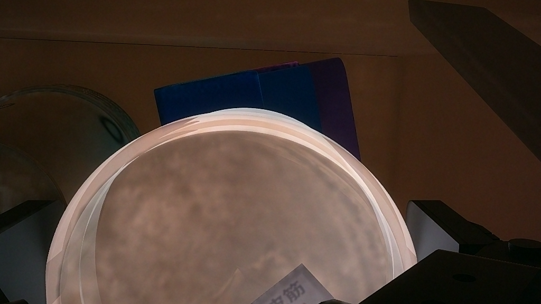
Operator: Along the optical axis, what's the offset from the surface at (10, 239) to the surface at (122, 119)?
Robot: Estimated 12.9 cm.
Operator: I'd like to know the distance between the surface at (47, 35) and the surface at (10, 239).
Robot: Roughly 15.2 cm.
Operator: How much distance separates the camera from the surface at (47, 35)?
Robot: The surface at (47, 35) sits about 23.3 cm away.
Operator: Estimate how far from the lens the surface at (45, 300) is.
Robot: About 11.9 cm.
Operator: Could you estimate how far the surface at (307, 93) is from the camera?
Robot: About 19.3 cm.
Operator: When you look at this picture and think about how far things are from the camera, which would you say is nearer, the surface at (44, 237) or the surface at (419, 174)?
Robot: It looks like the surface at (44, 237) is nearer.
